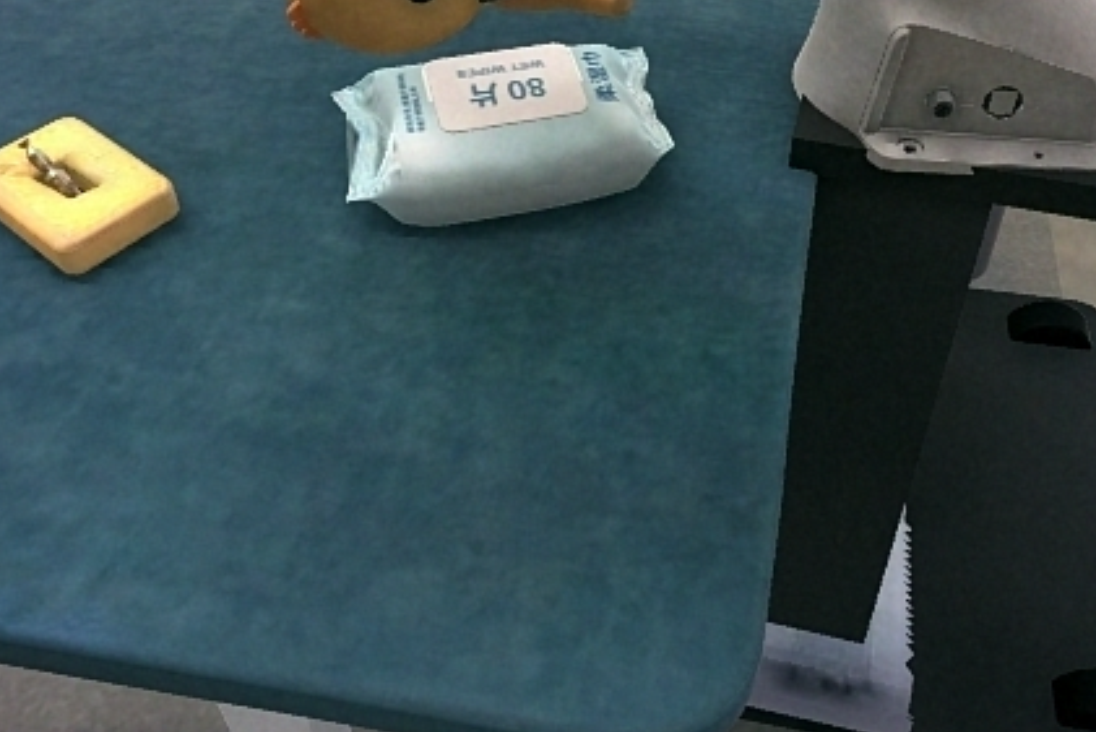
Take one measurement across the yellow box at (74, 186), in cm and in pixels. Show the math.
True size ≈ 8.1 cm
Endpoints: (29, 244), (111, 141)
Apparent size = sqrt((111 - 29)^2 + (244 - 141)^2) = 132 px
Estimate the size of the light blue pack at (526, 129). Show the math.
True size ≈ 18.9 cm
Endpoints: (349, 155), (653, 111)
Apparent size = sqrt((653 - 349)^2 + (155 - 111)^2) = 307 px
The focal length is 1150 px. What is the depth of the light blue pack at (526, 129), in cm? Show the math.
Depth = focal length * true size / apparent size = 1150 * 18.9 / 307 = 70.8 cm
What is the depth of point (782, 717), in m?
1.183
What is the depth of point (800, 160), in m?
0.723
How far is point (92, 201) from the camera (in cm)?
65.1
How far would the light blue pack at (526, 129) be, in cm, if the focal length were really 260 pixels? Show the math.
Depth = focal length * true size / apparent size = 260 * 18.9 / 307 = 16.0 cm
